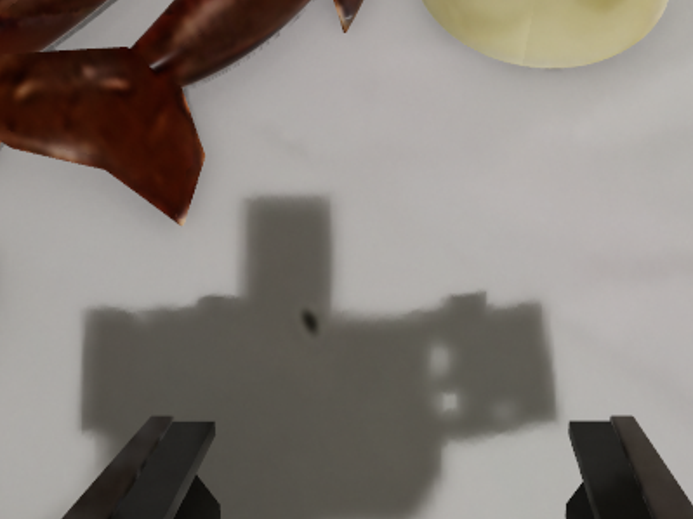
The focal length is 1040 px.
[INFO] estimated depth of the spot at (x=211, y=13): 0.371 metres
[INFO] the spot at (x=207, y=37) z distance from camera: 0.371 metres
[INFO] farther one between the spot at (x=603, y=488) and the spot at (x=58, y=110): the spot at (x=58, y=110)
[INFO] lens-to-spot at (x=610, y=49) distance: 0.392 metres
[INFO] the spot at (x=184, y=42) ↔ the spot at (x=58, y=110) distance: 0.053 metres
[INFO] the spot at (x=184, y=42) range from camera: 0.369 metres
[INFO] measured depth of the spot at (x=605, y=51): 0.391 metres
[INFO] distance between the spot at (x=603, y=488) and the spot at (x=207, y=37): 0.257 metres
